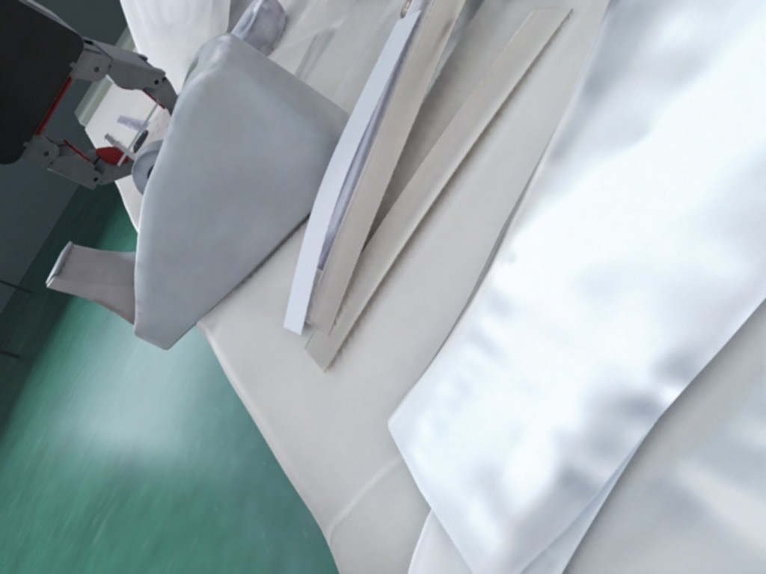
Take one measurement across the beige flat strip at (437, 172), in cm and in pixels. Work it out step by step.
True size ≈ 19.8 cm
Edge pixels: (311, 358), (549, 8)
Size in pixels = √((549 - 311)² + (358 - 8)²) = 423 px
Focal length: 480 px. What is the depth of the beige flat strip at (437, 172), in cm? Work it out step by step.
Depth = focal length × true size / size in pixels = 480 × 19.8 / 423 = 22.5 cm
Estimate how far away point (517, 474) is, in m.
0.13
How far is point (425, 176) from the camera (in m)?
0.23
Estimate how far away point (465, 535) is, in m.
0.13
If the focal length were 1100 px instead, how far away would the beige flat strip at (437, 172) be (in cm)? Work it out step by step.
Depth = focal length × true size / size in pixels = 1100 × 19.8 / 423 = 51.5 cm
